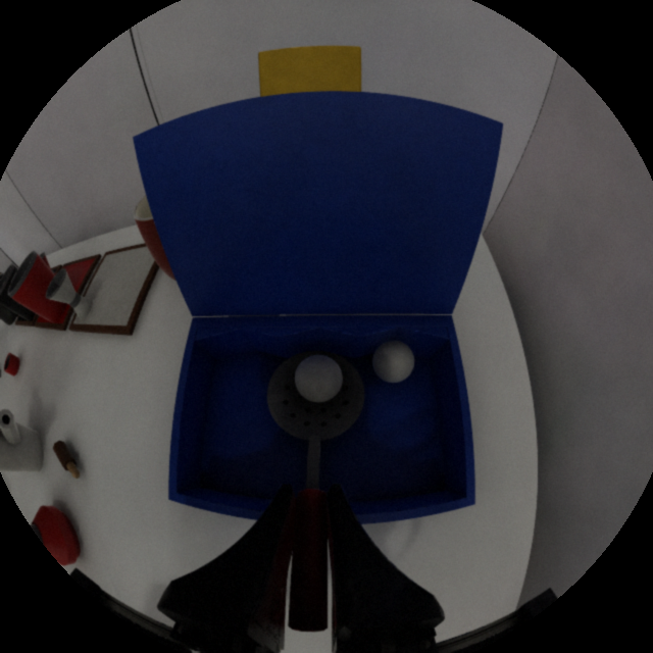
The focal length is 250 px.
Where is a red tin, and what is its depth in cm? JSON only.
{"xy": [55, 310], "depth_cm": 19.2}
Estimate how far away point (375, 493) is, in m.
0.124
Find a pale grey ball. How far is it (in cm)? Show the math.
Location: (392, 354)
Edges: (393, 340), (393, 382)
Apparent size = 382 - 340 = 42 px
Physical size ≈ 2.6 cm
Distance from the camera = focal length × physical size / apparent size = 250 × 2.6 / 42 = 15.5 cm
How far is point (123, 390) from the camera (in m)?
0.170
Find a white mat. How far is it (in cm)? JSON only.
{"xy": [118, 280], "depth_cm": 22.3}
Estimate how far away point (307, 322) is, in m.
0.145
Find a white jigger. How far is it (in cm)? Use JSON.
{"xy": [82, 306], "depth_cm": 19.4}
